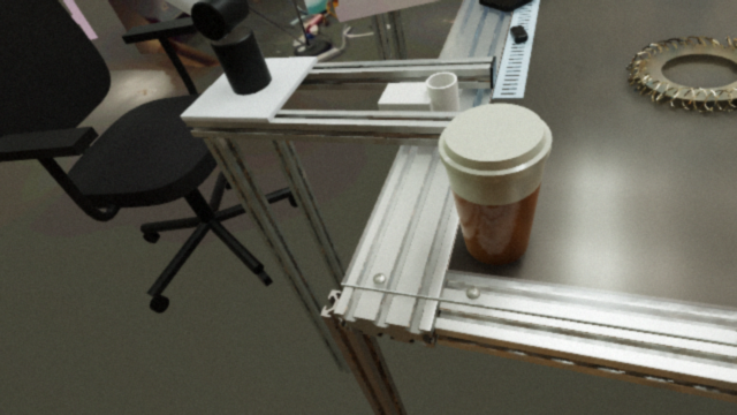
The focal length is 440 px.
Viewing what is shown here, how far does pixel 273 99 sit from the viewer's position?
59.6cm

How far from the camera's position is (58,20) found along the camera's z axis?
1.287 meters

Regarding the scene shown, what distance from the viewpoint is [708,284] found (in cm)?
33.6

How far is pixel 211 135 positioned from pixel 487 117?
43.8cm

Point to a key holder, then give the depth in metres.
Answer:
(653,70), 0.520 metres

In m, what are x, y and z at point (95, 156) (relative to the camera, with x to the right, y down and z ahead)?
(-0.823, -0.154, 1.320)

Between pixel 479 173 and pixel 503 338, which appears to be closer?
pixel 479 173

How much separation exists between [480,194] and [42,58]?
4.615ft

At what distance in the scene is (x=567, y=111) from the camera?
1.708ft

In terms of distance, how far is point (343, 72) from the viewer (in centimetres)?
63.1

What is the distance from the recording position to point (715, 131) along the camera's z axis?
0.445 meters

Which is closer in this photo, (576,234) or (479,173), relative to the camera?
(479,173)

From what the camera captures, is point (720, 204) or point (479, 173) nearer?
point (479, 173)

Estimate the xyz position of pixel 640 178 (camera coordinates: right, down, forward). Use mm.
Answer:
(263, -28, 424)

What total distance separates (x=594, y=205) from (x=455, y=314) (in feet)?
0.557

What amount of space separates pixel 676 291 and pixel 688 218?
80 mm

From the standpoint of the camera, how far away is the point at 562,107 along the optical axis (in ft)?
1.729

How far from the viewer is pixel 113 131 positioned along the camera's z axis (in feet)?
4.618
